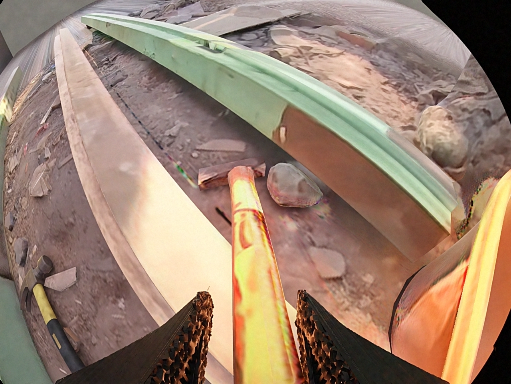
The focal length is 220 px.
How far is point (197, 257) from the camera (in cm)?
13.8
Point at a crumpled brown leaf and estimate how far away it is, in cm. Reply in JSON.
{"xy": [42, 189], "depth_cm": 26.6}
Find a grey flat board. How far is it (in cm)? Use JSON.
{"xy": [220, 30], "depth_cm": 45.0}
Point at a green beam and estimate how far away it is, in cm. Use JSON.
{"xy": [387, 197], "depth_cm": 15.8}
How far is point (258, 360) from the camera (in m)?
0.070
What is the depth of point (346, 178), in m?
0.180
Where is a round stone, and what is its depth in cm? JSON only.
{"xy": [288, 194], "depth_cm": 21.7}
